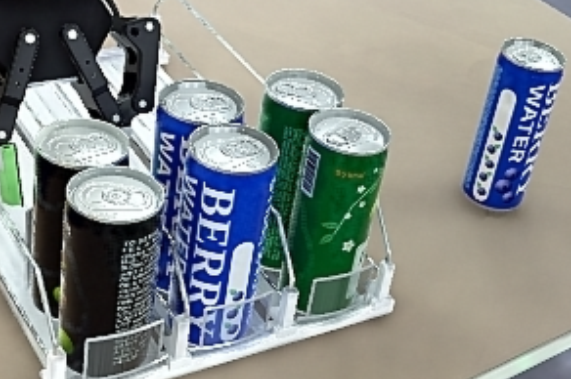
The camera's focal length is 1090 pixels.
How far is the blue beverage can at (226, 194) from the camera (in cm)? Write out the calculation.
Physical size ~ 10.9 cm
Edges: (213, 306), (235, 123)
Size in the image = sqrt((235 - 213)**2 + (306 - 123)**2) = 184 px
Distance from the camera = focal length * physical size / size in the image = 1090 * 10.9 / 184 = 64.6 cm
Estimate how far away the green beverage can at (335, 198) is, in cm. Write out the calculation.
Physical size ~ 10.9 cm
Edges: (320, 277), (354, 109)
Size in the image = sqrt((354 - 320)**2 + (277 - 109)**2) = 171 px
Distance from the camera = focal length * physical size / size in the image = 1090 * 10.9 / 171 = 69.5 cm
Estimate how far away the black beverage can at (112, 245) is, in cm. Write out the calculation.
Physical size ~ 9.5 cm
Edges: (108, 335), (116, 166)
Size in the image = sqrt((116 - 108)**2 + (335 - 166)**2) = 169 px
Distance from the camera = focal length * physical size / size in the image = 1090 * 9.5 / 169 = 61.3 cm
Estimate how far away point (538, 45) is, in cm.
85.8
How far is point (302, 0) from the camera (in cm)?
115.3
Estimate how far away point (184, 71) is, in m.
0.97
